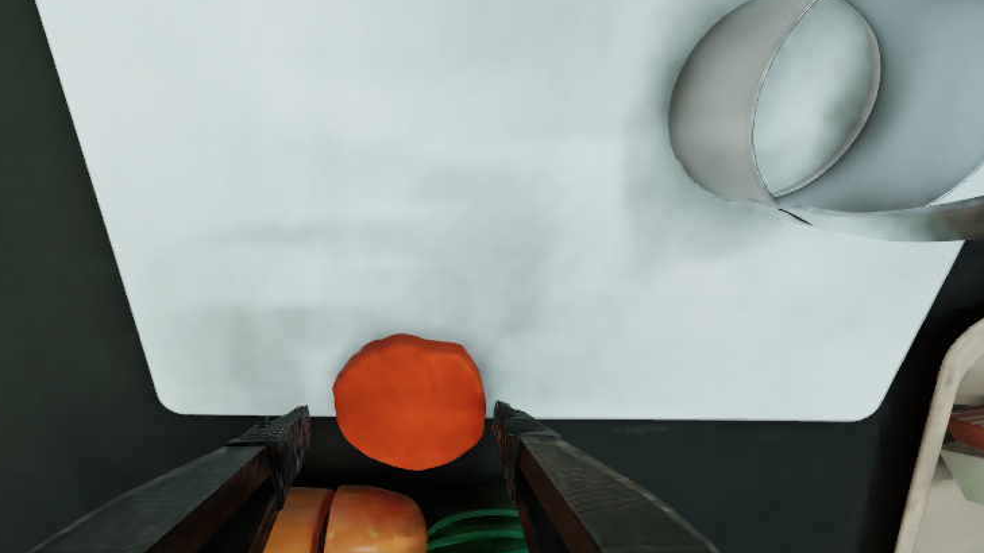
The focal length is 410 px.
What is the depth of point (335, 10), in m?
0.109
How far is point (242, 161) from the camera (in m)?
0.125
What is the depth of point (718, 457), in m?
0.174
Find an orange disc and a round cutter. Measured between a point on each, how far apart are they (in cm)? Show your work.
Orange disc: at (388, 420), depth ≈ 15.0 cm
Round cutter: at (926, 69), depth ≈ 10.1 cm
Gap in the image plane ≈ 17.1 cm
Depth gap = 15.0 − 10.1 = 4.9 cm
Total distance = √(gap in the image plane² + depth gap²) = √(17.1² + 4.9²) = 17.8 cm
